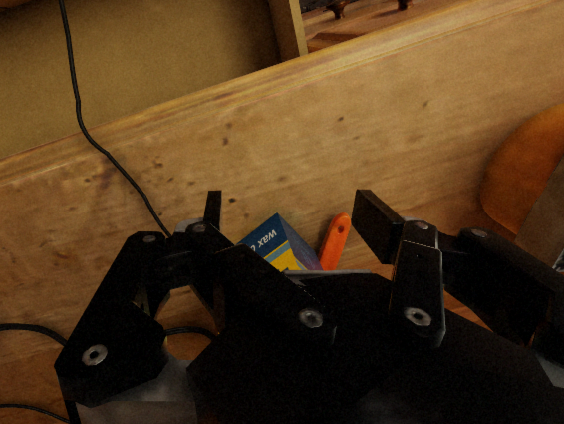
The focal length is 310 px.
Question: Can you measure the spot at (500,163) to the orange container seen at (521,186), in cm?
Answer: Looks like 2.5cm.

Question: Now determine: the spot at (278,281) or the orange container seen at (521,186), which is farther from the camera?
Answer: The orange container seen at (521,186) is further away.

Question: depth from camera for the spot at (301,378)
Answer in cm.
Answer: Somewhere near 7.1cm.

